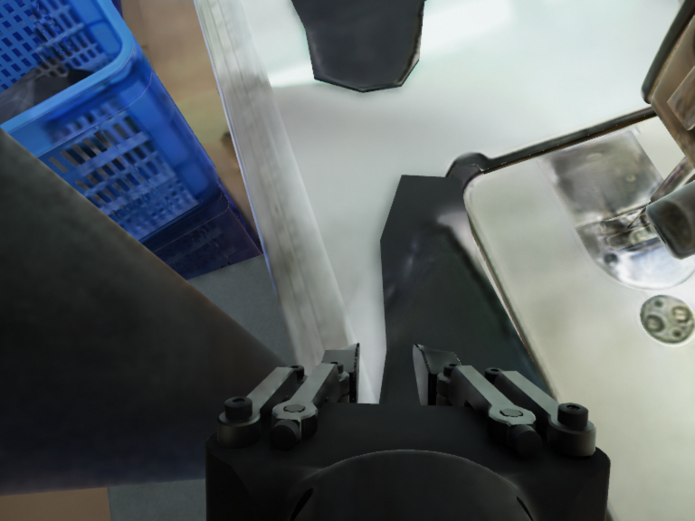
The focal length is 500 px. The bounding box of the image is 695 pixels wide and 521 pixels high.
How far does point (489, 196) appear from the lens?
29.9 cm

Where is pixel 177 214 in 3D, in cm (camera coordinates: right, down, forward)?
(-27.9, -7.5, 82.8)

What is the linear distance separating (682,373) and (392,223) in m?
0.17

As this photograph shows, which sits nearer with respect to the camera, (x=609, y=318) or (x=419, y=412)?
(x=419, y=412)

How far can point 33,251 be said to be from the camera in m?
0.15

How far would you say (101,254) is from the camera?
0.602 feet

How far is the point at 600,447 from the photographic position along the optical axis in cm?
24.3

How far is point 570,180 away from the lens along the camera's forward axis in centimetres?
29.7

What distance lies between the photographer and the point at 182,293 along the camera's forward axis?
260 mm

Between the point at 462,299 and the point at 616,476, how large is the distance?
0.11 meters

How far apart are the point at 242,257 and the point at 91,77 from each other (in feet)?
1.75

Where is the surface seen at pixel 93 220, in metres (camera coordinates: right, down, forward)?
(-0.095, -0.015, 0.190)

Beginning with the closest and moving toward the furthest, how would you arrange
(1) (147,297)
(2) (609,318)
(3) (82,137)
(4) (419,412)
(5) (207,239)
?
(4) (419,412), (1) (147,297), (2) (609,318), (3) (82,137), (5) (207,239)

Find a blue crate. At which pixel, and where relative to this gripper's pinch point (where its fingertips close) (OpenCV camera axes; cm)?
(222, 211), offset (-23.5, -12.7, 63.9)

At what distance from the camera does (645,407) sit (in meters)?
0.25

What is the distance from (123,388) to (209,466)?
10.2cm

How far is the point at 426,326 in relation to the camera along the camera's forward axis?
0.886 ft

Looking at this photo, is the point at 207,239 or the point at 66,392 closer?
the point at 66,392
